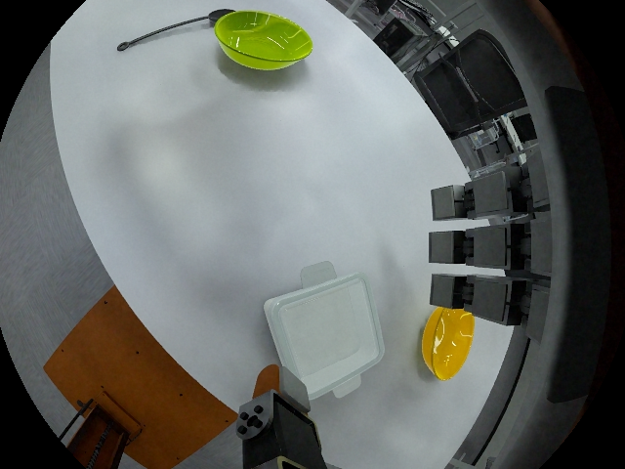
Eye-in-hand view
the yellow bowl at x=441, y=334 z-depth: 0.34 meters
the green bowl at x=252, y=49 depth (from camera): 0.26 meters
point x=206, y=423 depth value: 0.49 meters
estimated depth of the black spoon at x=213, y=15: 0.23 meters
